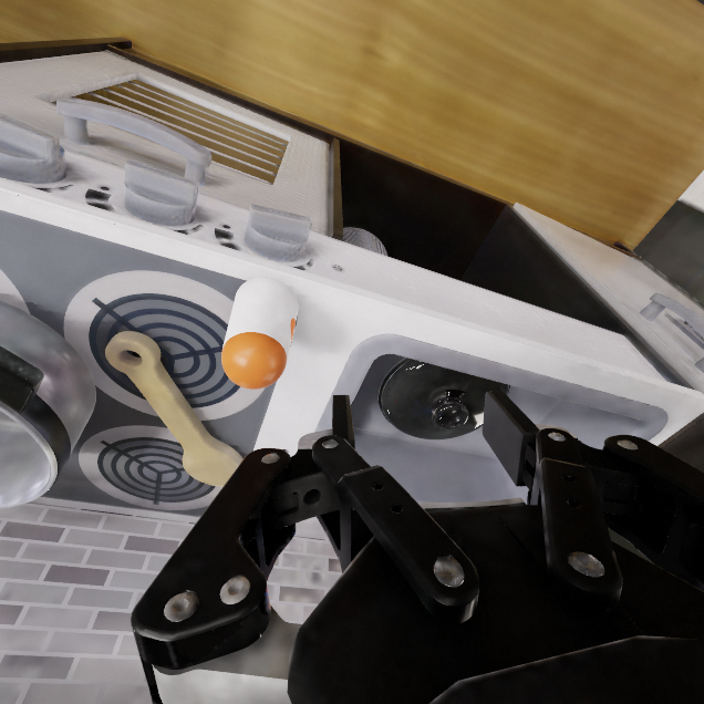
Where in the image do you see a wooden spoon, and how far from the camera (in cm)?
[203,454], 28.3 cm

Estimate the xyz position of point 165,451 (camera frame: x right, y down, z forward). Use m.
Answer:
(-0.141, 0.075, 0.296)

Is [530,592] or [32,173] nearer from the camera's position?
[530,592]

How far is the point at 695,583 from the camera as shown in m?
0.10

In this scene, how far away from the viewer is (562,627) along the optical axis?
0.219 feet

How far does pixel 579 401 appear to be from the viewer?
0.905ft

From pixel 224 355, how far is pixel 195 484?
20.3 cm

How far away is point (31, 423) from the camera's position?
0.610ft

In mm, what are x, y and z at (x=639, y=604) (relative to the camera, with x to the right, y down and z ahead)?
(53, 46, 71)

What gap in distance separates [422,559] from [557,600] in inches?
0.99

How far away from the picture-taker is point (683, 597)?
73 millimetres

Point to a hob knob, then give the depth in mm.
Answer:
(172, 193), 228 mm

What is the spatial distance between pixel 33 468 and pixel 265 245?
198 millimetres

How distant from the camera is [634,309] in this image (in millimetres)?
401

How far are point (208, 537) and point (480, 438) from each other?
1.225 feet

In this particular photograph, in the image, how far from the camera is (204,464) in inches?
11.50

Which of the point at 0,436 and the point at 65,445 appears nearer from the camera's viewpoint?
the point at 65,445

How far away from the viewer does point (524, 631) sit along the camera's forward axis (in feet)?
0.22

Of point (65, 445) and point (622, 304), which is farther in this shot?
point (622, 304)
